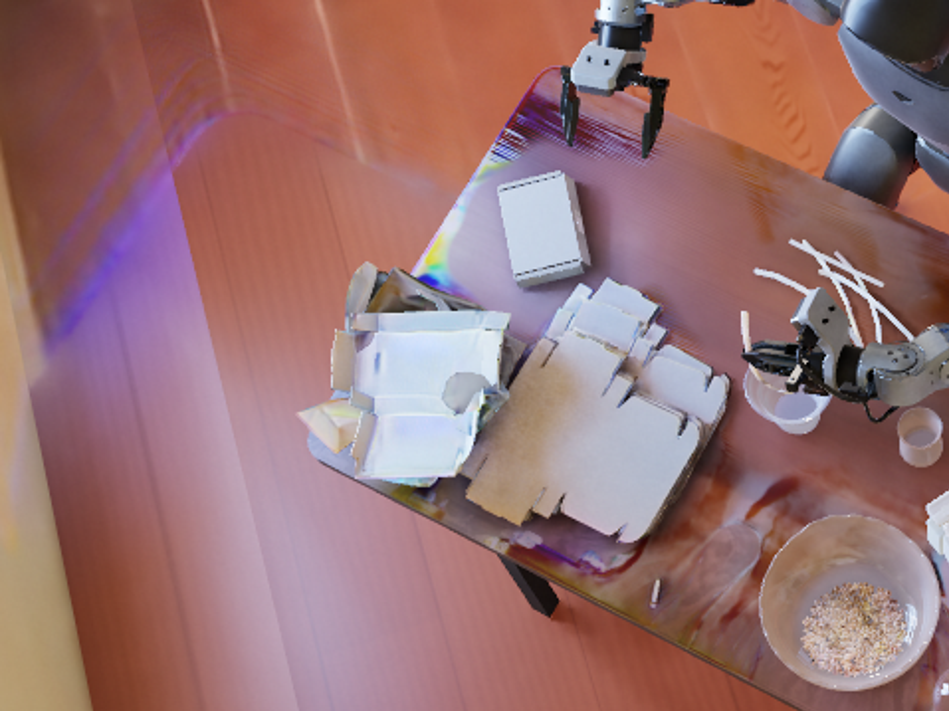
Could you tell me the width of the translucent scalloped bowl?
~0.19 m.
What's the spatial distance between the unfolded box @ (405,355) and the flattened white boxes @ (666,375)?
~0.31 m.
